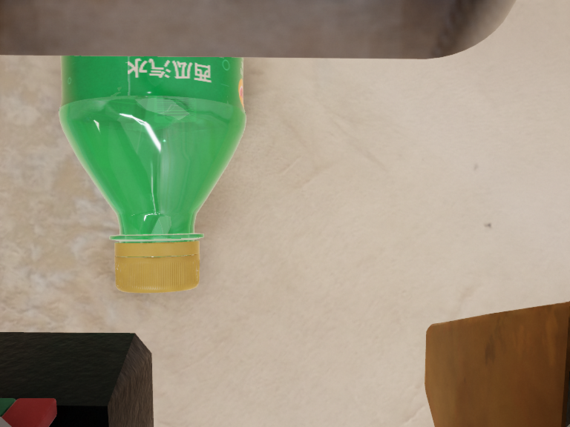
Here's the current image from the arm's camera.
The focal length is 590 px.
forward distance from the gripper tips along the approach axis to the point at 275,205:
0.123 m.
fingertip-nearest of the point at 328,93, the point at 559,273:
The point at 328,93.
sideways alignment to the point at 275,205:
0.011 m to the right.
EE vertical move in image to aim at the point at 275,205:
Up.
